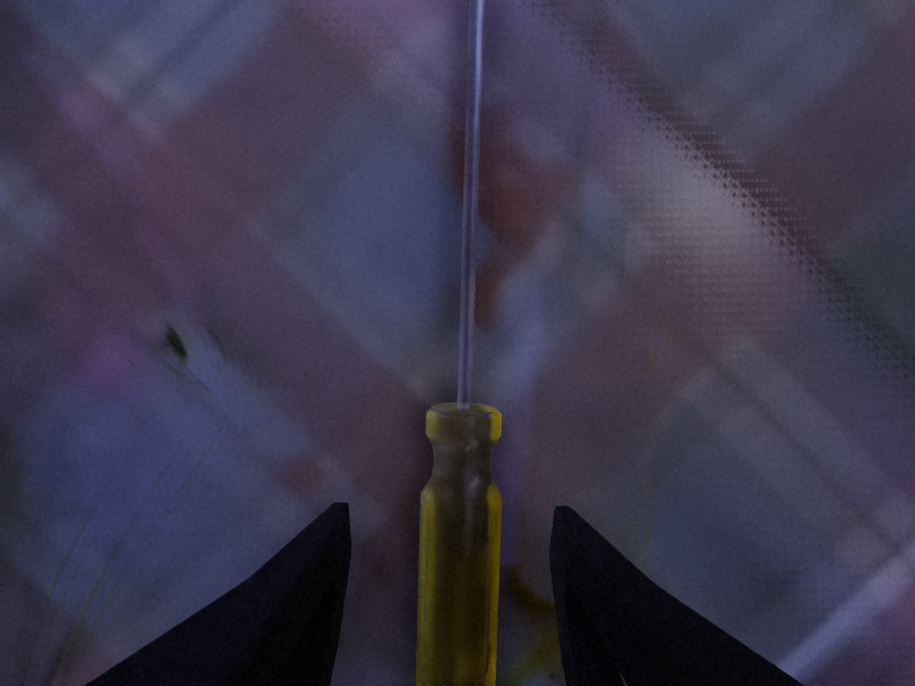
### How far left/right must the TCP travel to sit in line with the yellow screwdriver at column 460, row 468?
right by 0.2 cm

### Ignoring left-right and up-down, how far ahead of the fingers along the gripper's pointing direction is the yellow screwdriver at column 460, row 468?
roughly 1.2 cm

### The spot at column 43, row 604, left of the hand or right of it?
left

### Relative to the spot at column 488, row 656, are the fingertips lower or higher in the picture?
higher

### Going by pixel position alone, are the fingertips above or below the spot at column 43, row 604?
above

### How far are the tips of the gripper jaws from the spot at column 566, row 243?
roughly 7.4 cm

